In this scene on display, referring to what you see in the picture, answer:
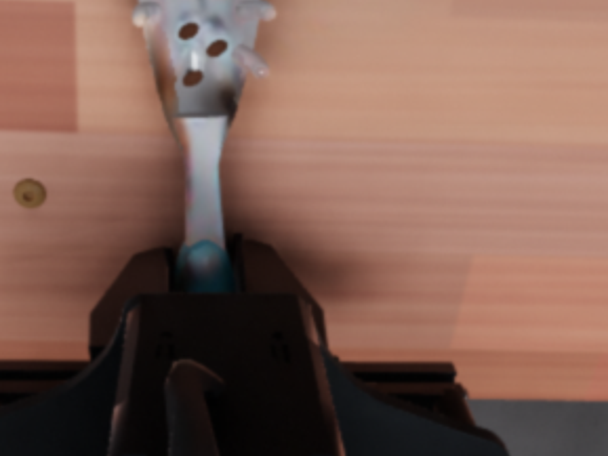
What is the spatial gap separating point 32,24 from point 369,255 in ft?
0.317

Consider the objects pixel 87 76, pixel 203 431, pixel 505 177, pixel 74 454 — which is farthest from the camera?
pixel 505 177

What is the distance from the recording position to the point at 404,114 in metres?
0.187

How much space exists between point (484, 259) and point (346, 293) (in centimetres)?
3.5

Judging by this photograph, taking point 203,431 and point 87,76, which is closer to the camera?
point 203,431

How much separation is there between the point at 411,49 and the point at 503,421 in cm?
86.9

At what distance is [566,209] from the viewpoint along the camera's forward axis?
206mm

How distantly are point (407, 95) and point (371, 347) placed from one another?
70 mm

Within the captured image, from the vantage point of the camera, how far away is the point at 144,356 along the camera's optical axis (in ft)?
0.367

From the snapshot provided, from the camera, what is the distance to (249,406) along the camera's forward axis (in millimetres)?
105

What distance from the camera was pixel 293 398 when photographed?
0.351 feet

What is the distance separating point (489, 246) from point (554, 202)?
18 mm

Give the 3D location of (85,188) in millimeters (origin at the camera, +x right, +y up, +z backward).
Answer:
(-51, 9, -184)

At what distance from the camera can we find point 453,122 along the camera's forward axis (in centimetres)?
19.0

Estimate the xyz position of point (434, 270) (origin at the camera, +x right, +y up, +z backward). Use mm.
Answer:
(32, -10, -210)

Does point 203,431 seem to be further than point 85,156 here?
No

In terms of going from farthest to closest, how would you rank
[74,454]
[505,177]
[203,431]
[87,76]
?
[505,177] > [87,76] > [74,454] > [203,431]

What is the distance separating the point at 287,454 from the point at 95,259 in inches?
4.30

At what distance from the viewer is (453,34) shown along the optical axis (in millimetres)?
180

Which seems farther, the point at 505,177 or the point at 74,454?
the point at 505,177

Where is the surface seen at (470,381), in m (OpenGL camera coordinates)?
(0.044, -0.042, -0.230)

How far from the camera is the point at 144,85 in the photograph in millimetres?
174

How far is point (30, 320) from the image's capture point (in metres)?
0.200
